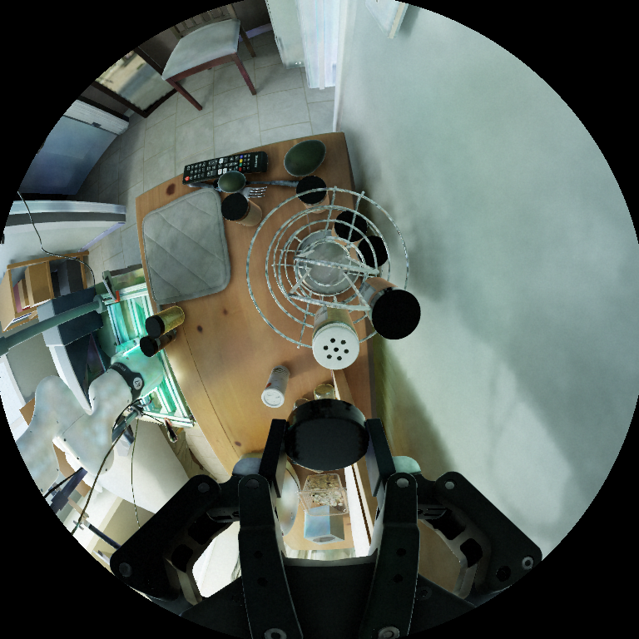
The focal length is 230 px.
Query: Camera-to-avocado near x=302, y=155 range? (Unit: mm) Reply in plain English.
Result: The distance between the lens and the avocado near x=302, y=155 is 293 millimeters.
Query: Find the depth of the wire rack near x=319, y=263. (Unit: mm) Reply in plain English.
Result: The camera is separated from the wire rack near x=319, y=263 by 144 millimeters.
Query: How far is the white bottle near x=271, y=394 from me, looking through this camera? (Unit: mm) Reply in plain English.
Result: The estimated depth of the white bottle near x=271, y=394 from the camera is 381 millimeters.
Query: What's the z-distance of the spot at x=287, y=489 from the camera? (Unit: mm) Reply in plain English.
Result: The spot at x=287, y=489 lies at roughly 468 millimeters from the camera.
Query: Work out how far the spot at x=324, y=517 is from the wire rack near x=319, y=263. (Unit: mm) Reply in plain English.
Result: The segment joining the spot at x=324, y=517 and the wire rack near x=319, y=263 has a length of 862 millimeters.
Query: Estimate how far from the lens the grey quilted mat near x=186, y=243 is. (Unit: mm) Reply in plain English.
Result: The picture puts the grey quilted mat near x=186, y=243 at a depth of 382 millimeters.
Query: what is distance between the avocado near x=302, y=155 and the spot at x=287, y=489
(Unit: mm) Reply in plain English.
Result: Going straight from the avocado near x=302, y=155 to the spot at x=287, y=489 covers 726 millimeters.
